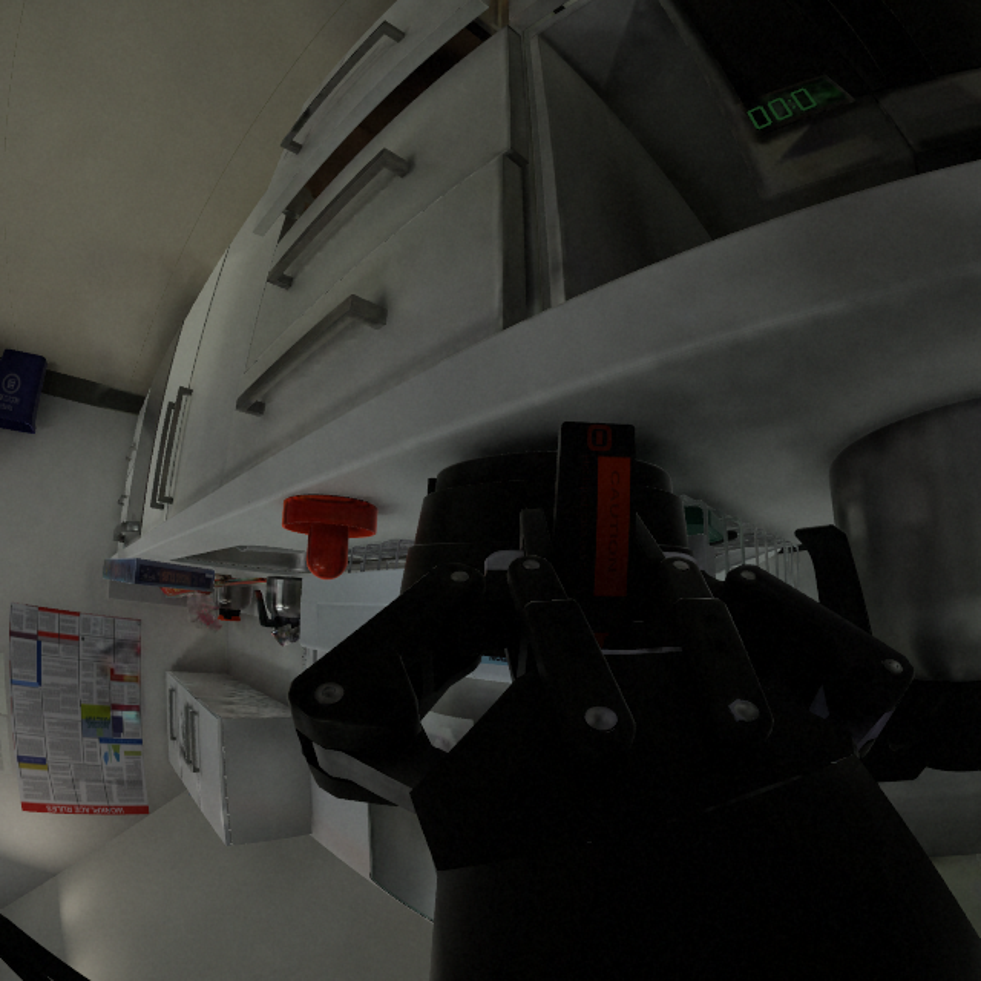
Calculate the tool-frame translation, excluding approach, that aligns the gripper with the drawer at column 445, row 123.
72 millimetres left; 235 millimetres up.
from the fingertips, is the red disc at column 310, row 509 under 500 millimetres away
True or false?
True.
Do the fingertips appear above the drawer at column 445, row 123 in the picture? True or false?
False.
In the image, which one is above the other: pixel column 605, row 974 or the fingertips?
The fingertips.
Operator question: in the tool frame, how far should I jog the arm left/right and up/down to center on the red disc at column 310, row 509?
159 millimetres left; 62 millimetres down.
